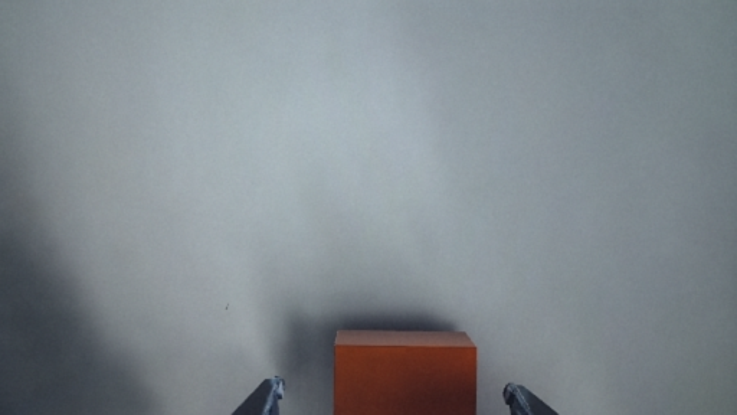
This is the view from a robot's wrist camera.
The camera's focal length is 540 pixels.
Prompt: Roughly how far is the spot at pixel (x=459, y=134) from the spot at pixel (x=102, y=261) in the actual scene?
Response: About 0.094m

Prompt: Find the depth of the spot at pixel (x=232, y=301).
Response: About 0.135m

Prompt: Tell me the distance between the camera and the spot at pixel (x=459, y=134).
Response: About 0.133m

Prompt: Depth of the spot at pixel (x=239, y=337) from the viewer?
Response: About 0.136m

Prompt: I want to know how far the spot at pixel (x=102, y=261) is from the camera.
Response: About 0.135m

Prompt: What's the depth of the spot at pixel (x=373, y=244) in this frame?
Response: About 0.134m

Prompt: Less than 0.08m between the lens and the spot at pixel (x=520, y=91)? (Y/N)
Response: N

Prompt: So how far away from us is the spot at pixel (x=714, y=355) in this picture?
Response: About 0.136m

